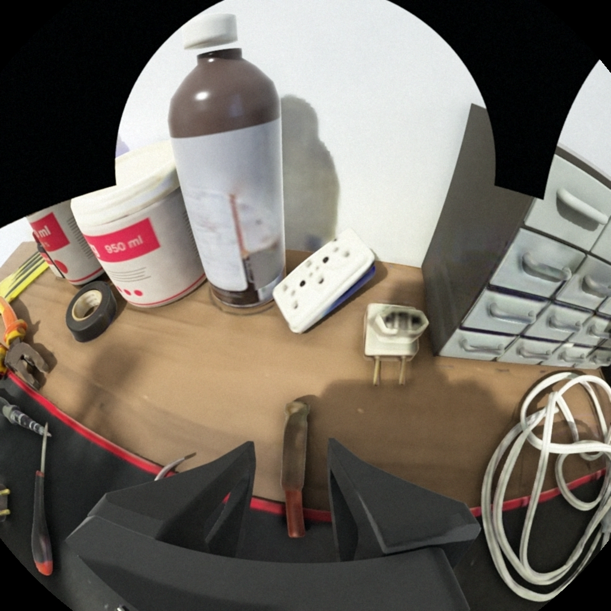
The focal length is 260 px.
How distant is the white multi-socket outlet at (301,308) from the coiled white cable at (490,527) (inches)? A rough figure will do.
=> It's about 8 inches.
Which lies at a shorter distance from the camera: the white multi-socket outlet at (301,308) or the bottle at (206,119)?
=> Pretty sure it's the bottle.
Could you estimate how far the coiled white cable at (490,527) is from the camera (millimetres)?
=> Somewhere near 89 millimetres.
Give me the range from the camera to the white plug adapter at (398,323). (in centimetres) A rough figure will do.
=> That's 16 centimetres.
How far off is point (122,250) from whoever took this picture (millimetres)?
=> Point (122,250) sits about 150 millimetres away.
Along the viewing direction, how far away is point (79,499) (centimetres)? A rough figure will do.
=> The depth is 10 centimetres.
